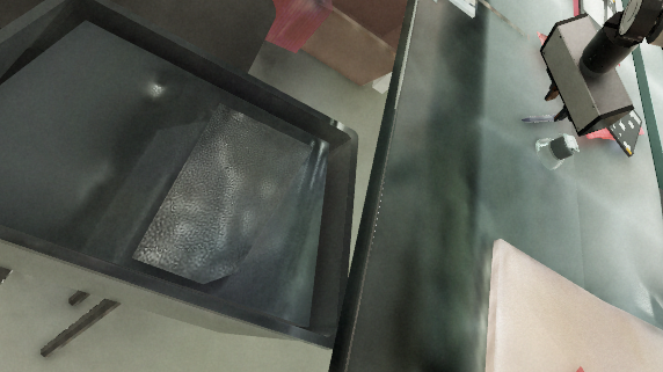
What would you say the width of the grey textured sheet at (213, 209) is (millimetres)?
119mm
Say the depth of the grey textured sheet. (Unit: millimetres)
562mm
